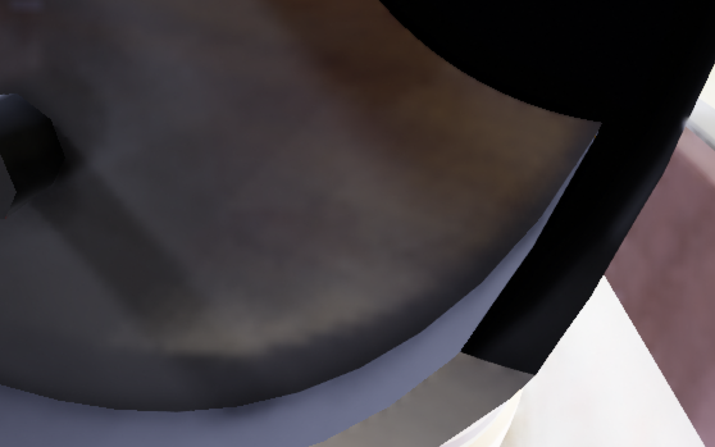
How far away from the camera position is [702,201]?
0.214 feet

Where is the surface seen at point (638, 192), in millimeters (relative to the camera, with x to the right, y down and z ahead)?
(6, -1, 18)

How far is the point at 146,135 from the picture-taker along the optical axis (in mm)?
21

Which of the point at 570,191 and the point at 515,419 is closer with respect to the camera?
the point at 570,191

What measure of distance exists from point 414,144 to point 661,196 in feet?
0.199

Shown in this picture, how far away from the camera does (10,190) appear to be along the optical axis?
0.021 metres

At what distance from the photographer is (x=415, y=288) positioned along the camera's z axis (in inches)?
0.82

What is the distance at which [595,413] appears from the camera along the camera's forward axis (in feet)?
0.353

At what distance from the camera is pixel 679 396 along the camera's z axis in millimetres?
70

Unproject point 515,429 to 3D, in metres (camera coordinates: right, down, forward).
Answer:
(0.020, 0.026, 0.106)

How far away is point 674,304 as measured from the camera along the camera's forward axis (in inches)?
2.79

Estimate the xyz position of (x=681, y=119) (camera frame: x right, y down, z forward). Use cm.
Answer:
(0.7, -0.2, 1.7)

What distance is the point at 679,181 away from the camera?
0.070 m

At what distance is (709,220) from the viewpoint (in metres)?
0.064

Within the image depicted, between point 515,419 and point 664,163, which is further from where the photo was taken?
point 515,419

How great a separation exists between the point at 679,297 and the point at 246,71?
5.9cm

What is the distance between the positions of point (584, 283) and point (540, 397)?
0.312 ft

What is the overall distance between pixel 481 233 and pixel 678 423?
99 millimetres
